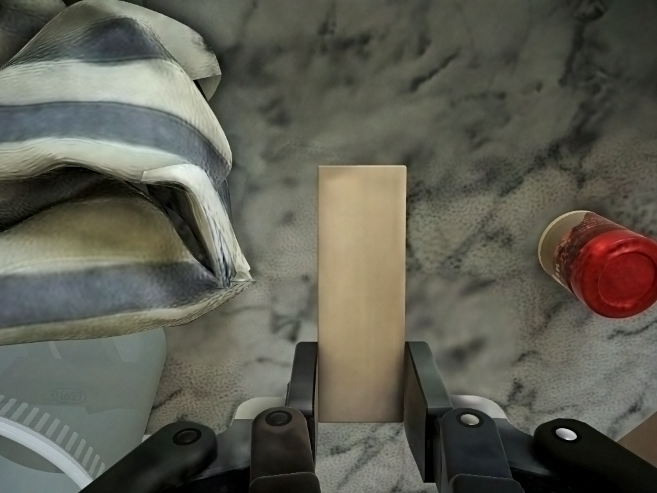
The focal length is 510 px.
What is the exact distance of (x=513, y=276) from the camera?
0.305 metres

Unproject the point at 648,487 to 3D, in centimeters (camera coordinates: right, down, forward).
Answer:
(5.6, 4.2, 8.9)

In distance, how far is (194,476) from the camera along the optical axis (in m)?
0.098

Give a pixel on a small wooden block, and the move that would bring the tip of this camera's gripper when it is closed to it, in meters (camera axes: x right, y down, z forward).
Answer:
(355,340), offset (-0.002, -0.011, -0.008)

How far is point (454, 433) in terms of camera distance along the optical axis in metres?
0.104

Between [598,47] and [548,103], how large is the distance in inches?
1.40

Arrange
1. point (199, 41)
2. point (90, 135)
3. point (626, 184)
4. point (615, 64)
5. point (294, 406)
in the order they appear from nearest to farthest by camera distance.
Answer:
point (294, 406), point (90, 135), point (199, 41), point (615, 64), point (626, 184)

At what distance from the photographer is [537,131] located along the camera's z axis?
27.6 cm

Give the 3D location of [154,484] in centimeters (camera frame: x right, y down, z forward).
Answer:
(-3.1, 4.3, 9.1)

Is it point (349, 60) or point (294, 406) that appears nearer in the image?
point (294, 406)

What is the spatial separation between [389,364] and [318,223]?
4.6 centimetres

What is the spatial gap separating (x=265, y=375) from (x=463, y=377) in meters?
0.127

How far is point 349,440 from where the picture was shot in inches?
13.35

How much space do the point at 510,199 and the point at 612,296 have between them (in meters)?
0.074

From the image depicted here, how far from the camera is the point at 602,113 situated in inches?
10.79

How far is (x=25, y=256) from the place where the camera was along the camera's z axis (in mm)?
198

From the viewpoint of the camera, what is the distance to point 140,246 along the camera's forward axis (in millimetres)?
219

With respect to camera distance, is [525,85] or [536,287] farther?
[536,287]
